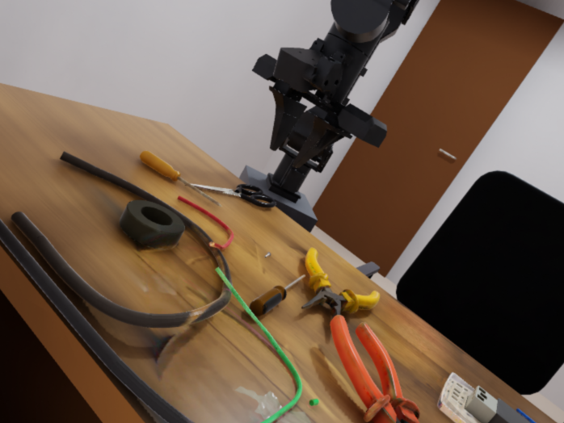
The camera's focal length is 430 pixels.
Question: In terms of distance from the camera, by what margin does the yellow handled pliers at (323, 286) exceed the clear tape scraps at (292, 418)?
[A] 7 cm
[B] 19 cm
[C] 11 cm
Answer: B

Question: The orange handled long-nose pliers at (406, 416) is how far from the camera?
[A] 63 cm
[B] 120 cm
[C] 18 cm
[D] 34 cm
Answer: D

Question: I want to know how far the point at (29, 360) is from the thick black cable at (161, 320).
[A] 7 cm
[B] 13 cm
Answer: B

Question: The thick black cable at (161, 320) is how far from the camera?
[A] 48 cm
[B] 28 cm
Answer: B

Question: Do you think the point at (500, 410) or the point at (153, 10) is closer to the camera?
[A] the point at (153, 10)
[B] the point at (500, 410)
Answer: B

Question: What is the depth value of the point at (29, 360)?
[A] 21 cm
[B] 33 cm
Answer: B

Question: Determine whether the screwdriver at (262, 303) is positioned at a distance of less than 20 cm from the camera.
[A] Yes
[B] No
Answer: B

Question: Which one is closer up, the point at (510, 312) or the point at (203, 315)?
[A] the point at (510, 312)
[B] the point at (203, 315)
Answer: B

